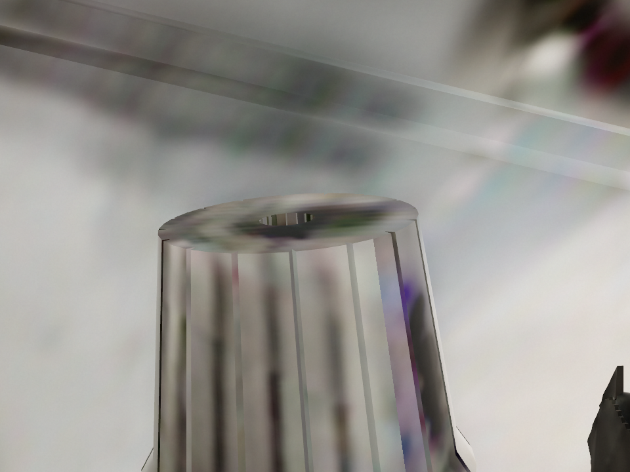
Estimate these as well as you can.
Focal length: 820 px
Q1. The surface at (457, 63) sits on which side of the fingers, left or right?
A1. right

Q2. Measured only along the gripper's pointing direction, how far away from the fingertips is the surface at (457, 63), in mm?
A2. 53

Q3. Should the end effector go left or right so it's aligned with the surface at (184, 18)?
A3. left

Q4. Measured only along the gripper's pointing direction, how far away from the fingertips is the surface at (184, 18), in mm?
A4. 56

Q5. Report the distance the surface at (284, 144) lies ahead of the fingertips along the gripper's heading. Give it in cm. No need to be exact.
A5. 5

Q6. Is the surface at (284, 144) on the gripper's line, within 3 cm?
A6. Yes

